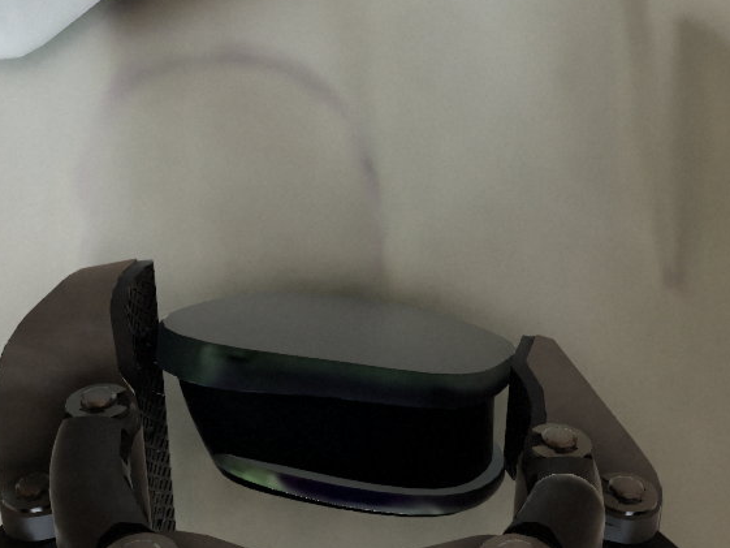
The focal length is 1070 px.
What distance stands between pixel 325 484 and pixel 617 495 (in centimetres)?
4.5

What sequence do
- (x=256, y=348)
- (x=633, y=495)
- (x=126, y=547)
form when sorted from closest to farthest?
(x=126, y=547) < (x=633, y=495) < (x=256, y=348)

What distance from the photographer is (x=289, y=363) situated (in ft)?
0.554

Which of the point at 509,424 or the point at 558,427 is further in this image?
the point at 509,424

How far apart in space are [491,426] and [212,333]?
0.052 metres

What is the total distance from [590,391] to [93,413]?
0.262ft

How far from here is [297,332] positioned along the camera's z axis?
7.30 inches

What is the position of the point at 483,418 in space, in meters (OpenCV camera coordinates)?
(0.020, 0.025, 0.184)

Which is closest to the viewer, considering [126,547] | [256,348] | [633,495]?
[126,547]

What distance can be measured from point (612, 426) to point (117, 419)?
76 mm

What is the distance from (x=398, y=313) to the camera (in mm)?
215

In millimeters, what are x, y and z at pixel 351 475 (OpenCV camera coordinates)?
(-2, 32, 172)

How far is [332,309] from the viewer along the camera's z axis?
21.0 centimetres

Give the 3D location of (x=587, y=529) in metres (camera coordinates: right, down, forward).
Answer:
(0.026, 0.030, 0.127)

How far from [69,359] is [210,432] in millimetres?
31

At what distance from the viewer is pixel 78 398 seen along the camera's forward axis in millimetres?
148

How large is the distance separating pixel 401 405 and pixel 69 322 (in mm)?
53

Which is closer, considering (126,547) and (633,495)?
(126,547)

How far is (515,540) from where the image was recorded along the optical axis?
0.122 metres

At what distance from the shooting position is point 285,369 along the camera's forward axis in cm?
16.9

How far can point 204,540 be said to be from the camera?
13.0 cm

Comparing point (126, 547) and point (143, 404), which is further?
point (143, 404)

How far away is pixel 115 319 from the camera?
0.158m
